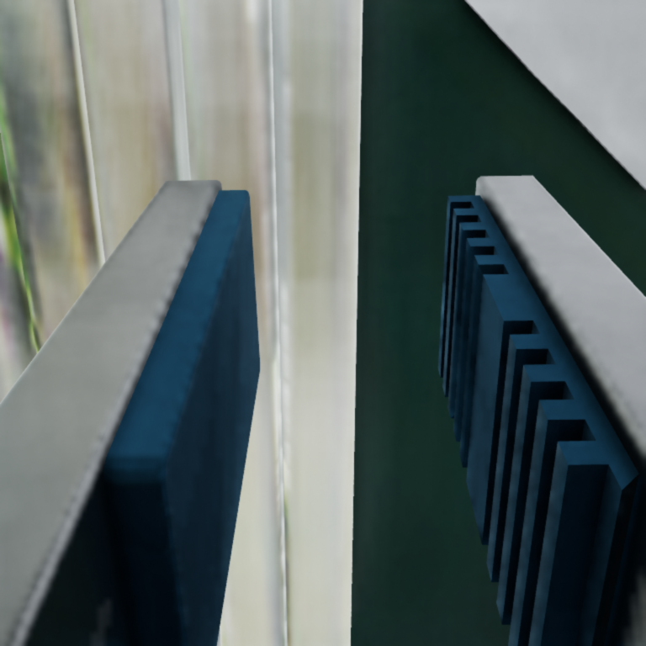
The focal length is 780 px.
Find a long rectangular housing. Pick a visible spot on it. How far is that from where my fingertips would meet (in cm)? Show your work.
Where the fingertips would meet: at (349, 282), depth ≈ 8.4 cm
Long rectangular housing: at (322, 168), depth ≈ 10.5 cm
Ahead = object depth − fingertip depth = 10.5 − 8.4 = 2.1 cm
Right of the fingertips ≈ -0.3 cm
Down from the fingertips ≈ -1.7 cm
Straight-line distance = √(ahead² + right² + down²) = √(2.1² + (-0.3)² + (-1.7)²) = 2.7 cm
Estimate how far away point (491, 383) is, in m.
0.057
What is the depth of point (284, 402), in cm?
12.2
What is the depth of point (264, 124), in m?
0.106
